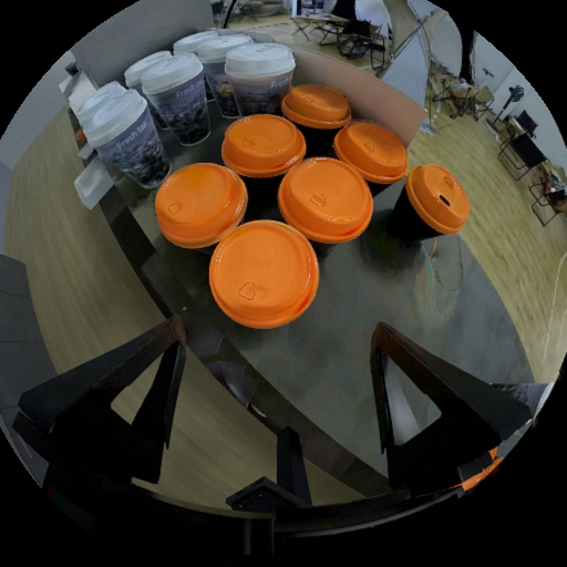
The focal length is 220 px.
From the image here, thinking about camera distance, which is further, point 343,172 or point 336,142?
point 336,142

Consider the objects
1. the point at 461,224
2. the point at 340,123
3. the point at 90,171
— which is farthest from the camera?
the point at 90,171

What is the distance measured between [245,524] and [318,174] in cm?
20.4

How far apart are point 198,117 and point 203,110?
1.4 cm

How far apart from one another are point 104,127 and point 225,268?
0.701 feet

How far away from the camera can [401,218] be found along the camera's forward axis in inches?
9.09

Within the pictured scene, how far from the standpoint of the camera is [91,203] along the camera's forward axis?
0.602 metres

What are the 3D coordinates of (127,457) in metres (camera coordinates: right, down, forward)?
(-0.054, 0.060, 0.044)

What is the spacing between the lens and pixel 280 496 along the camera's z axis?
19.3 centimetres

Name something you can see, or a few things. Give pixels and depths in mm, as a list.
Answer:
- black cup (419, 230): 214 mm

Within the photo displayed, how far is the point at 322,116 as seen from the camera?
0.195m

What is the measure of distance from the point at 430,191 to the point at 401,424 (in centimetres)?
20.2

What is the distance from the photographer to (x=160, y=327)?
0.081 m

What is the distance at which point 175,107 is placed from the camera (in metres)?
0.200

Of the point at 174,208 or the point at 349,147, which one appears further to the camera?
the point at 349,147

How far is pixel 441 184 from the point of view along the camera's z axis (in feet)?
0.575

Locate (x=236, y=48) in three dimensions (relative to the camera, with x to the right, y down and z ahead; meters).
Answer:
(-0.059, -0.296, 0.155)

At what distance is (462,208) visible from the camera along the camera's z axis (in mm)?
171
